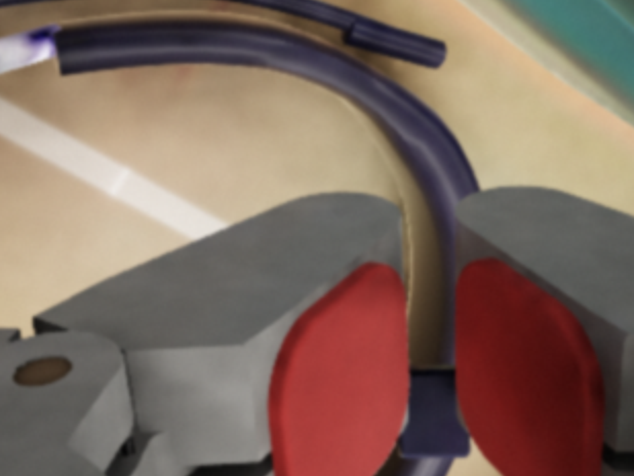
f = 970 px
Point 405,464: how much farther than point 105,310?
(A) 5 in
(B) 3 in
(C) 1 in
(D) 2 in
(A) 5 in
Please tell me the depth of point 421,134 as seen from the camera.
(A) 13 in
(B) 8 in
(B) 8 in
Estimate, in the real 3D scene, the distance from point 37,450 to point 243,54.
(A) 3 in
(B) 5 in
(B) 5 in
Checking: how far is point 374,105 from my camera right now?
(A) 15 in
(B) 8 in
(B) 8 in
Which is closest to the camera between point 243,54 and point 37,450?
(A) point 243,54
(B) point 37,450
(B) point 37,450
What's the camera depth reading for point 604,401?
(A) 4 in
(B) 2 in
(A) 4 in
